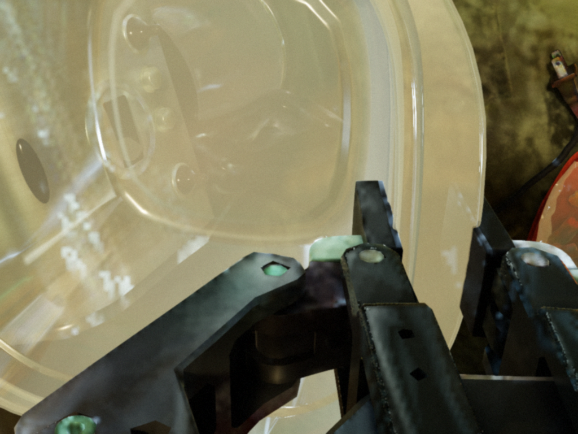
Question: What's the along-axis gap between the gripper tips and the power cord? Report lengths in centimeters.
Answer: 32.7 centimetres

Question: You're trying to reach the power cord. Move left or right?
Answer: right

